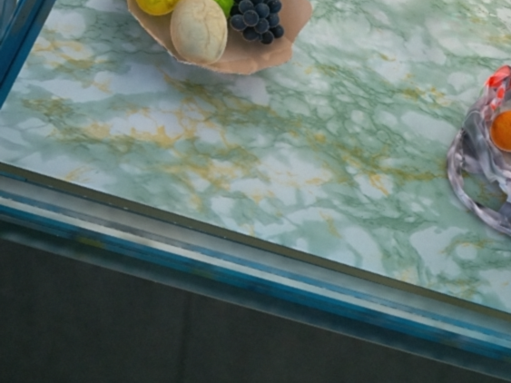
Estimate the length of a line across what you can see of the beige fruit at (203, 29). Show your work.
True size: about 6.7 cm
Opposite edges: (170, 29), (226, 29)
Size in the image = 226 - 170 = 56 px
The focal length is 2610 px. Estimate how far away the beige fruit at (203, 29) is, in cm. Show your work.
Distance = focal length * true size / size in the image = 2610 * 6.7 / 56 = 312.3 cm
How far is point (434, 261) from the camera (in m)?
3.158
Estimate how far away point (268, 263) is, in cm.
308.3
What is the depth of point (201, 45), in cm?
311.4
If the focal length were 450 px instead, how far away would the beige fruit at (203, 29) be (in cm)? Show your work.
Distance = focal length * true size / size in the image = 450 * 6.7 / 56 = 53.8 cm
